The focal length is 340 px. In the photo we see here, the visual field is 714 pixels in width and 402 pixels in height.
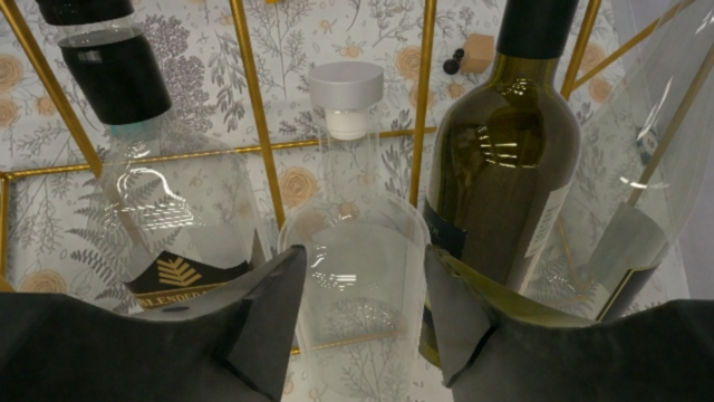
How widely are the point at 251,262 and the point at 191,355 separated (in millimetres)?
126

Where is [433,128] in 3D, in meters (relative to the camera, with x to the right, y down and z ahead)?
(0.078, -0.073, 0.347)

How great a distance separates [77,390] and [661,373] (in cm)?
6.2

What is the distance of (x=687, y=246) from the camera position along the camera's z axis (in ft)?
1.170

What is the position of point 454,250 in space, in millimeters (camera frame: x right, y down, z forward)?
(56, 29, 196)

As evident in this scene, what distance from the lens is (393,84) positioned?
359mm

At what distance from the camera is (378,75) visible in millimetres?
139

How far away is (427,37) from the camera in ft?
0.527

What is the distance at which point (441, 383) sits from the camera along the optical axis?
0.311 meters

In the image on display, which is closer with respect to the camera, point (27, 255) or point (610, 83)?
point (27, 255)

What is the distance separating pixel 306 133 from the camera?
342mm

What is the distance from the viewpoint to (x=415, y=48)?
36.9 cm

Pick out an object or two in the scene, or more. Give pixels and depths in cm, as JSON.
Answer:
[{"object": "small tan block", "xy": [482, 56], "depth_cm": 34.3}, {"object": "clear bottle", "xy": [176, 202], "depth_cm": 14.6}, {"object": "gold wire rack", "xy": [95, 164], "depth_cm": 17.0}]

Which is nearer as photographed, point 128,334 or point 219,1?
point 128,334

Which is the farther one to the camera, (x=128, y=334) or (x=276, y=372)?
(x=276, y=372)

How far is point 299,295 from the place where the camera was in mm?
136

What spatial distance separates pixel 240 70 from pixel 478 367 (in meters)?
0.348

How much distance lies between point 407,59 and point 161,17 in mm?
259
